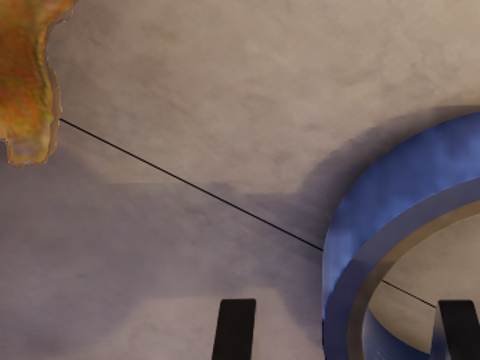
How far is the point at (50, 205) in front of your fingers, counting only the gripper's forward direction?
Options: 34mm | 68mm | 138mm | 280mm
34mm
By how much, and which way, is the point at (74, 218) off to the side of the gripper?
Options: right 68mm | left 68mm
left 68mm
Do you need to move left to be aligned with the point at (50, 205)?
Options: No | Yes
Yes
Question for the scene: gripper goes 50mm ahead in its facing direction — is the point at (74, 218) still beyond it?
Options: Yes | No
No
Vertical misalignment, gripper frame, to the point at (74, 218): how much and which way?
Up 2mm.
